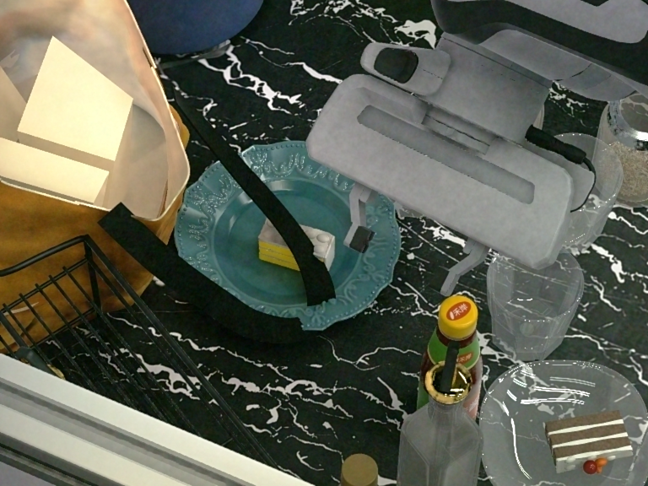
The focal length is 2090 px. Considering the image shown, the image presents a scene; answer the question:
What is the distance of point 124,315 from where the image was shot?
1888mm

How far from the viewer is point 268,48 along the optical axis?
6.710ft

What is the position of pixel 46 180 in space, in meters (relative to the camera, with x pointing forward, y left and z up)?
(1.744, 0.231, 0.052)

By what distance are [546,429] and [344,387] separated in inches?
7.19

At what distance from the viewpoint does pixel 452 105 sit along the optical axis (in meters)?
1.480

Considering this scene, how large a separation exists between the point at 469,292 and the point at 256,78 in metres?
0.310

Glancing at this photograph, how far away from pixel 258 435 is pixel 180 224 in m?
0.218

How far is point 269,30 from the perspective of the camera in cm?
205.6

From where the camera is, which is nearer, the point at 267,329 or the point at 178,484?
the point at 178,484

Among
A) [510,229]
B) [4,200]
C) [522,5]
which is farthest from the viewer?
[4,200]

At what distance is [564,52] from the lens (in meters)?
1.387

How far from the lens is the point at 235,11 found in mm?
2007

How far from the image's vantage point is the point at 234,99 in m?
2.013

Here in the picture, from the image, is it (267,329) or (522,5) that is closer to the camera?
(522,5)

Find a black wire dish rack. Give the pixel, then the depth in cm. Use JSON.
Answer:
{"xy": [97, 302], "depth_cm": 182.5}

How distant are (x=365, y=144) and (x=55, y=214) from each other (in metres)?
0.326

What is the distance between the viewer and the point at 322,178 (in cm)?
194.8

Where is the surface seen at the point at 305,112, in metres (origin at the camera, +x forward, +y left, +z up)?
(2.006, 0.018, 0.125)
